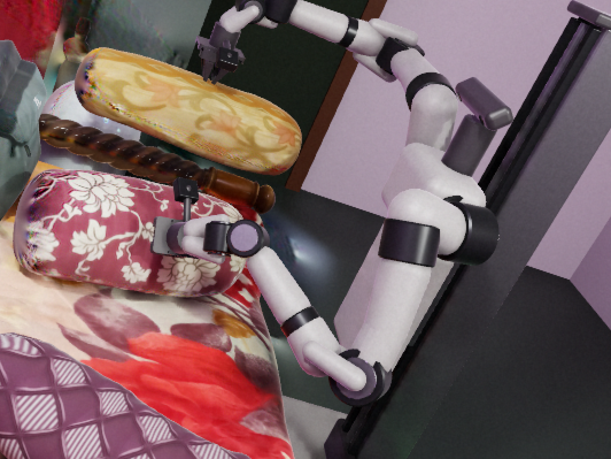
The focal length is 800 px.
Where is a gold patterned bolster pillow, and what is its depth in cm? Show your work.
Pixel: (106, 75)
Opposite edges: (76, 71), (299, 151)
Apparent size = √((299 - 76)² + (151 - 71)²) = 237 px
True size ≈ 50.4 cm
Distance from the camera = focal length × true size / apparent size = 800 × 50.4 / 237 = 170.1 cm
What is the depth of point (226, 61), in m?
1.606
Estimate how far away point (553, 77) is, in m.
1.331
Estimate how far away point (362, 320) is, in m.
1.478
